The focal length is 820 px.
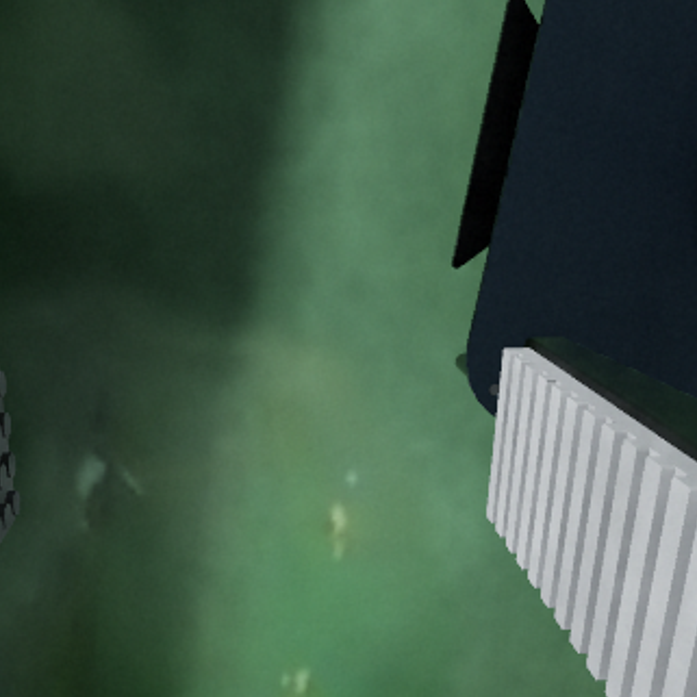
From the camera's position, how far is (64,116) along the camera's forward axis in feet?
3.180

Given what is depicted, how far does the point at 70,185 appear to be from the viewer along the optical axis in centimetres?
98.5

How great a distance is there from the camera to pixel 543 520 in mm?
87

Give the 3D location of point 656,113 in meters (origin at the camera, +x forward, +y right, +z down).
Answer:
(0.800, 0.257, -0.193)

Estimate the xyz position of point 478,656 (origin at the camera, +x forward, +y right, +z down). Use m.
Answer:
(1.195, 0.186, 0.458)

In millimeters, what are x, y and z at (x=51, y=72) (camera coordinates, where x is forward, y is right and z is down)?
(958, -346, -308)

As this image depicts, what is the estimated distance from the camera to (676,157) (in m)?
0.811

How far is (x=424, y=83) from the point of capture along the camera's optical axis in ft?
3.344

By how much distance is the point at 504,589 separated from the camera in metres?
1.176

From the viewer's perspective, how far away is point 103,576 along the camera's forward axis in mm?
1094

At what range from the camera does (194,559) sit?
1106 millimetres

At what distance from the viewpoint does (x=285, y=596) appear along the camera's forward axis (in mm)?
1136
